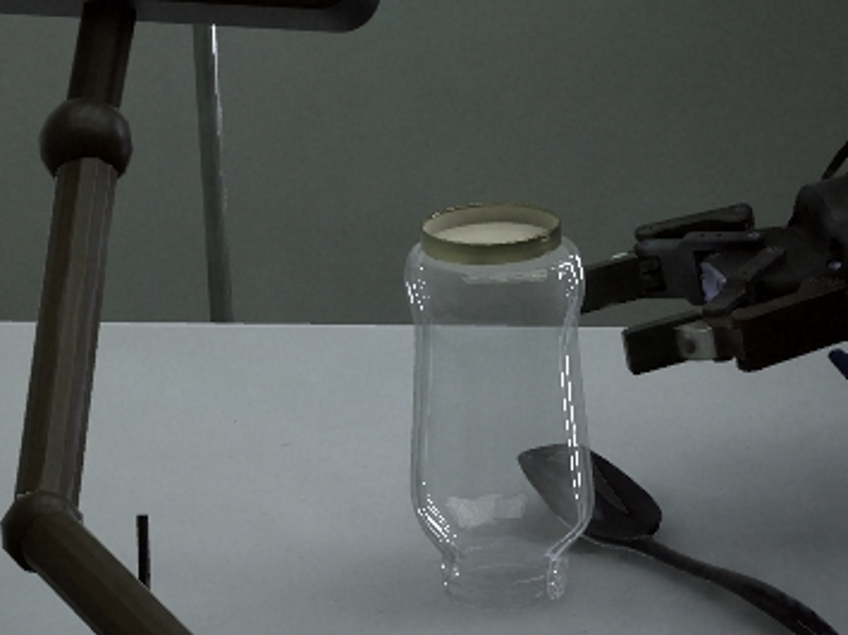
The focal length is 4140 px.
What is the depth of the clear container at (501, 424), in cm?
192.7
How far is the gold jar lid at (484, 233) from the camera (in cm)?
190.6
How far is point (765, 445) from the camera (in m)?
2.146
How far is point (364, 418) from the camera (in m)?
2.215
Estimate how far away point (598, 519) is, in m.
2.042
